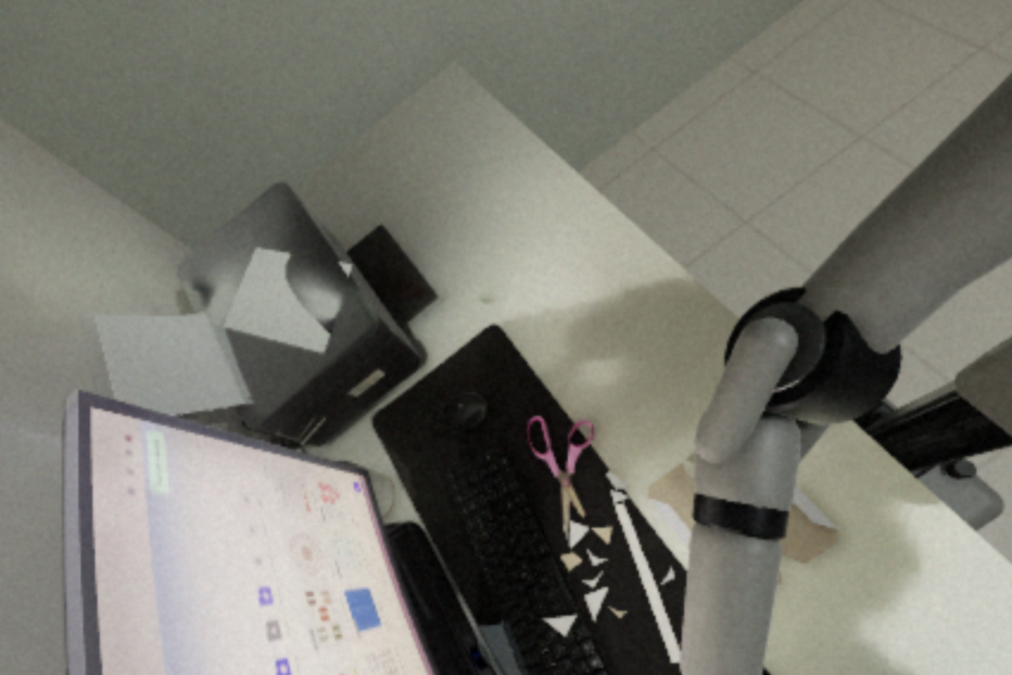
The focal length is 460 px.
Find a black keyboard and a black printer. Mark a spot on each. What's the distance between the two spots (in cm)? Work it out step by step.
Black keyboard: at (514, 566), depth ≈ 64.8 cm
Black printer: at (340, 305), depth ≈ 68.9 cm
Offset across the image ≈ 45.7 cm
Depth offset = 68.9 − 64.8 = 4.1 cm
Distance = √(offset across the image² + depth offset²) = √(45.7² + 4.1²) = 45.9 cm
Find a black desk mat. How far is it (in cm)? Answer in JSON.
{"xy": [409, 440], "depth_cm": 76.8}
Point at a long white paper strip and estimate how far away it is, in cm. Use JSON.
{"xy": [623, 512], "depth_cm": 64.1}
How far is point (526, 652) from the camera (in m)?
0.61
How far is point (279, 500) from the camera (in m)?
0.45
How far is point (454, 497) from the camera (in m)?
0.70
